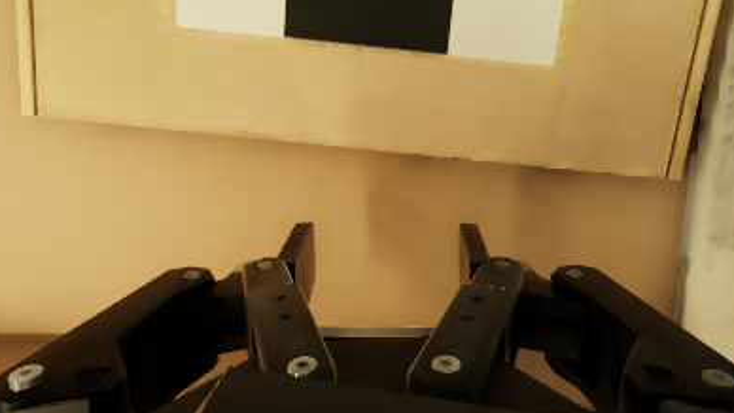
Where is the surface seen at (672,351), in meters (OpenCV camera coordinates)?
(0.060, 0.028, 0.105)

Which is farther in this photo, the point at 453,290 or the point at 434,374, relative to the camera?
the point at 453,290

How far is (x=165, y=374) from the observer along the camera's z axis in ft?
0.473

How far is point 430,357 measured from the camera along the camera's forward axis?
10.0 centimetres

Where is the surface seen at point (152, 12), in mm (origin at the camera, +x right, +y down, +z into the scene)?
(-71, -65, 180)

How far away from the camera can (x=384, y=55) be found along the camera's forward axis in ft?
0.591

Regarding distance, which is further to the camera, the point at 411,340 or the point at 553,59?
the point at 553,59

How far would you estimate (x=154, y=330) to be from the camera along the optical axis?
5.12 inches

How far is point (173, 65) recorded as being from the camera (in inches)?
7.29

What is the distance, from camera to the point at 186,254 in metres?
0.231

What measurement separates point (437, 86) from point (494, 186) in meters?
0.054

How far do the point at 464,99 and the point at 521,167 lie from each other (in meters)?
0.046

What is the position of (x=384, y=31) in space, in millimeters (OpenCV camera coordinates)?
(6, -59, 178)

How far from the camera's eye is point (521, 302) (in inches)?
5.61

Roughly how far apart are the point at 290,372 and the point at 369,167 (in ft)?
0.421

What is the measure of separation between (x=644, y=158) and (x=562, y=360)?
0.084 m

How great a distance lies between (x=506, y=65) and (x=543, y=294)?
80 millimetres

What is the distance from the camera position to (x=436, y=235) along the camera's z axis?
22.3 cm

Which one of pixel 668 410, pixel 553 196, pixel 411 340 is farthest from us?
pixel 553 196

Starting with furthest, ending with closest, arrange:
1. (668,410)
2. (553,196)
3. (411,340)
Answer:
(553,196) → (411,340) → (668,410)

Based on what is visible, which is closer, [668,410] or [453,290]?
[668,410]

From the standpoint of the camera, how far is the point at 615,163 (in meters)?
0.186

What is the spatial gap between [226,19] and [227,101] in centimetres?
2.7
